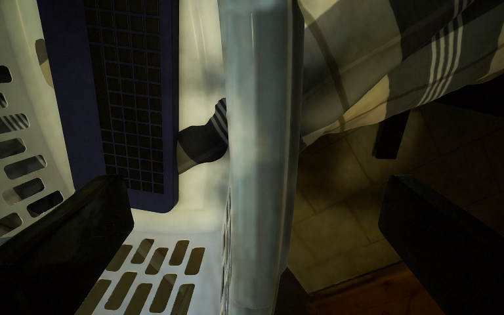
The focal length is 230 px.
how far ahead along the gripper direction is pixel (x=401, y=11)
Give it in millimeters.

216 millimeters.

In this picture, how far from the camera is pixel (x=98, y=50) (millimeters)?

294 millimeters.

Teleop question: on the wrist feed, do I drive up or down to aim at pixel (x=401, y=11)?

Up.

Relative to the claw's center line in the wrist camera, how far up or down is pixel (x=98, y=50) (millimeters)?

Up 56 millimeters.

